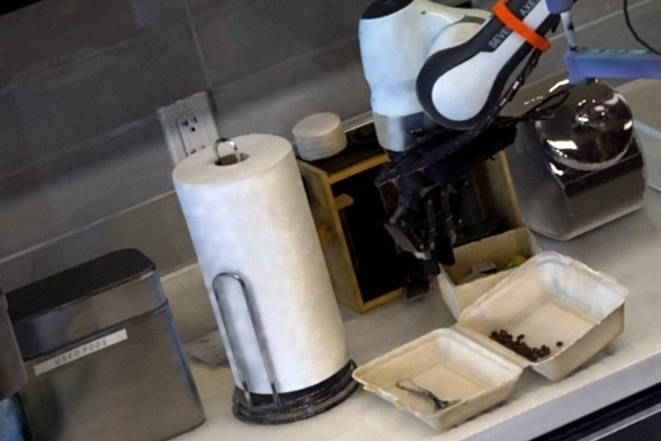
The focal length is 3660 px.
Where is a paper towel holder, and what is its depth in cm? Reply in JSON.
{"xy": [283, 399], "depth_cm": 448.3}
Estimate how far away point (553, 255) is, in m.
4.562
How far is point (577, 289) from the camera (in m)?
4.517
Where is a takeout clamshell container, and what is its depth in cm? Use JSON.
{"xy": [563, 312], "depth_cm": 452.0}
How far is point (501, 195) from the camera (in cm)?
482.2
